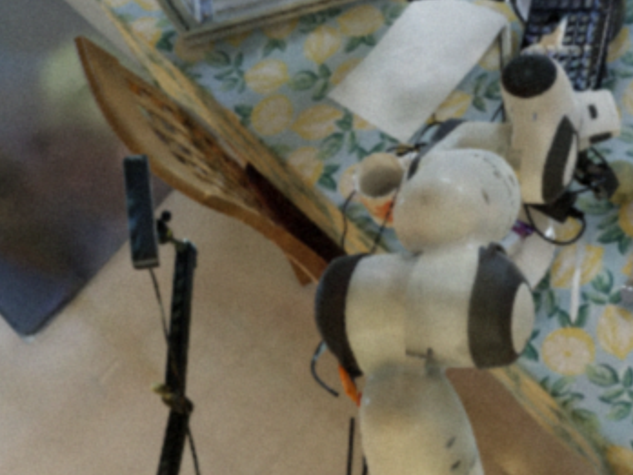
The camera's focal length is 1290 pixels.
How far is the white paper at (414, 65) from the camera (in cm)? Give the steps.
Physical span ≈ 27.4 cm
Edge pixels: (365, 119), (473, 3)
Span in pixels = √((473 − 365)² + (119 − 3)²) = 158 px
Depth = focal length × physical span / span in pixels = 1290 × 27.4 / 158 = 223.7 cm
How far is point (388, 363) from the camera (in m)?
1.24
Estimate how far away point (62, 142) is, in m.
3.25
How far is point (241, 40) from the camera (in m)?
2.29
